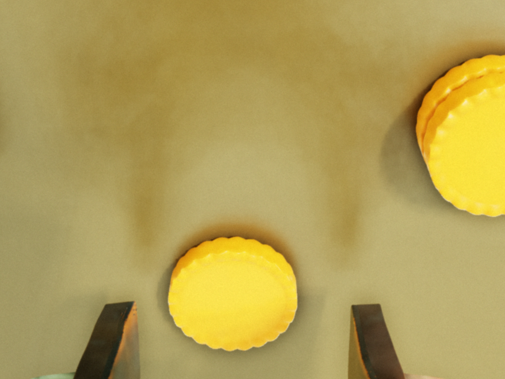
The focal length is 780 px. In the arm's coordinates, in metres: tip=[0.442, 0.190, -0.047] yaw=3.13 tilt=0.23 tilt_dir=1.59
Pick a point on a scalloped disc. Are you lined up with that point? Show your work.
Scalloped disc: at (250, 305)
Where the gripper would land: (245, 306)
Error right in the image: about 0.001 m
Error up in the image: about 0.001 m
Image right, in the arm's axes = (cos(yaw), sin(yaw)) = (cos(3.13), sin(3.13)) = (-1.000, 0.012)
Image up, in the arm's axes = (-sin(yaw), cos(yaw)) = (-0.012, -1.000)
Move = error right * image right + error up * image up = 0.001 * (-1.000, 0.012) + 0.001 * (-0.012, -1.000) = (-0.001, -0.001) m
New position = tip + move = (0.442, 0.190) + (-0.001, -0.001) = (0.441, 0.189) m
Distance to move = sqrt((-0.001)^2 + (-0.001)^2) = 0.001 m
Lined up (within 0.02 m)? 0.001 < 0.02, so yes
